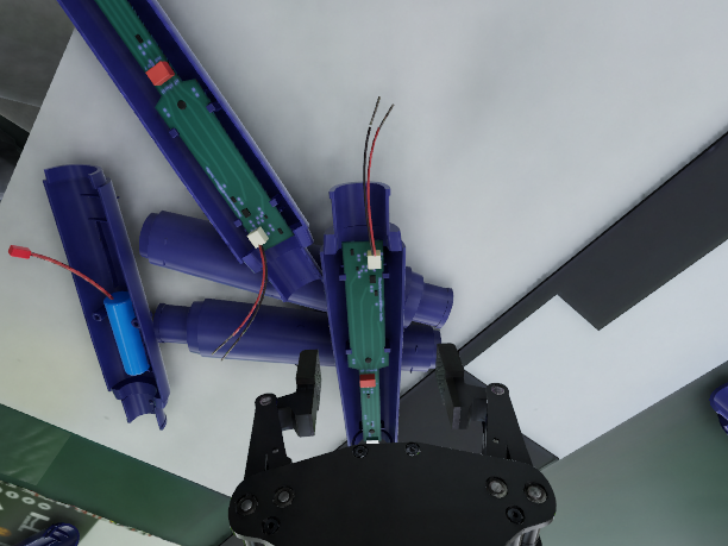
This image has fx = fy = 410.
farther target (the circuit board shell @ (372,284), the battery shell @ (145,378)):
The battery shell
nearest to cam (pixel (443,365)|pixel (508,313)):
Pixel (443,365)
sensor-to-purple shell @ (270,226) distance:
19 cm
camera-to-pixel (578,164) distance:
20 cm
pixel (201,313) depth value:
23 cm
